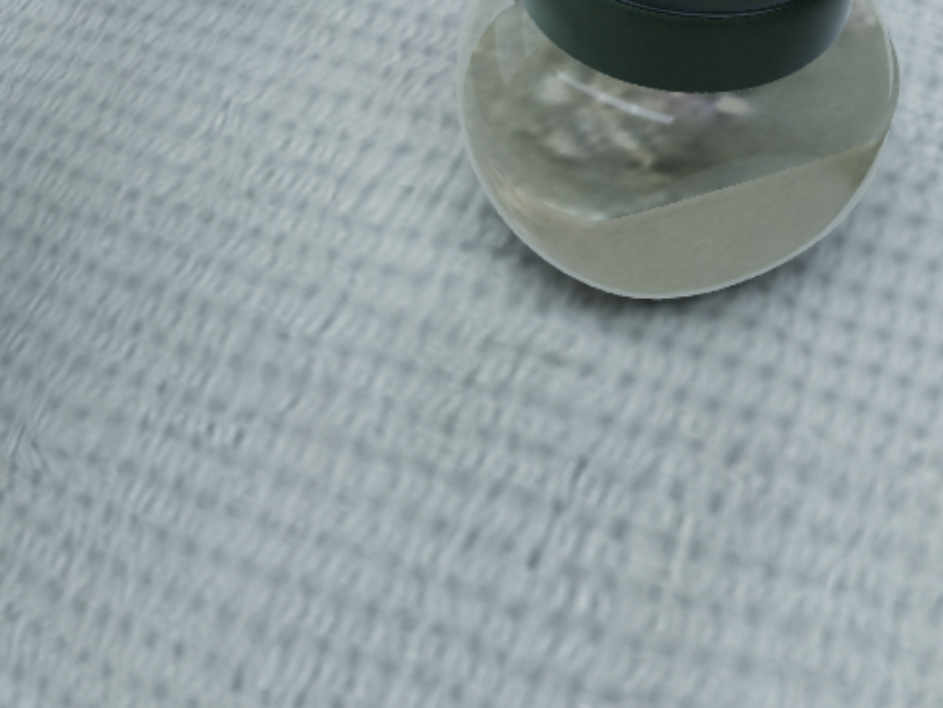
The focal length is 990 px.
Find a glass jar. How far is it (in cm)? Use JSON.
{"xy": [628, 182], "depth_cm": 17.5}
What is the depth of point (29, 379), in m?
0.23
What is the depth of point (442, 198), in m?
0.25
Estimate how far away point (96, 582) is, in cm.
21.0
